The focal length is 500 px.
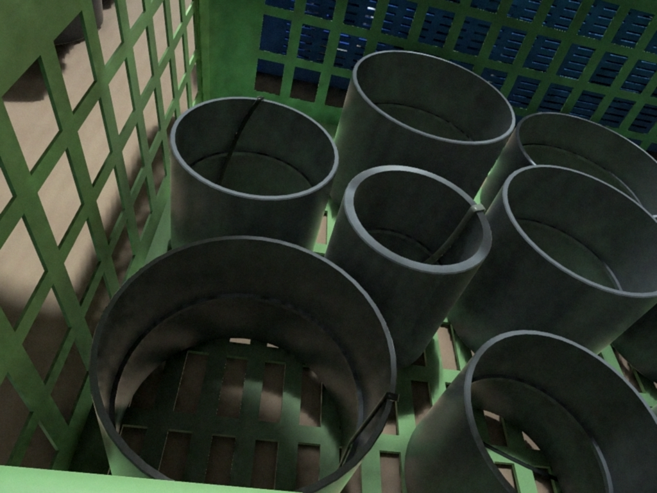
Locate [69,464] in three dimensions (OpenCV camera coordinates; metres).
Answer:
(-0.091, 0.076, 0.175)

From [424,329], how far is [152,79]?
0.16 metres

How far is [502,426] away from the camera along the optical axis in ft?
0.75

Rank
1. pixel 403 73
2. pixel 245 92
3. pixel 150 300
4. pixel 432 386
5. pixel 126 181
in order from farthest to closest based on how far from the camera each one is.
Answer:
pixel 245 92 > pixel 403 73 > pixel 432 386 > pixel 126 181 > pixel 150 300

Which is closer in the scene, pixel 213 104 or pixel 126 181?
pixel 126 181

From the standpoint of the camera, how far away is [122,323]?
0.16 meters

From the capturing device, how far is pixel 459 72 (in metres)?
0.30

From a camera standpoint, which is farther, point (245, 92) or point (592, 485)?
point (245, 92)

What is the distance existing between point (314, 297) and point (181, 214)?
0.07 metres

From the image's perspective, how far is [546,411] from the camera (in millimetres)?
208

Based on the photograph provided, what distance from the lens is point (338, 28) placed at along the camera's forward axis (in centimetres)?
31.7

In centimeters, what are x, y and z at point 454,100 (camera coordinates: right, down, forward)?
(8.0, -9.2, 31.6)

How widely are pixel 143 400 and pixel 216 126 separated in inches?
5.13

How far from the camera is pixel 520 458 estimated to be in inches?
8.44

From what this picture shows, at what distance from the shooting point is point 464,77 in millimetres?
305

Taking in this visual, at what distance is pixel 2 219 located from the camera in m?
0.12

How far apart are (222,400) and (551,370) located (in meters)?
0.13
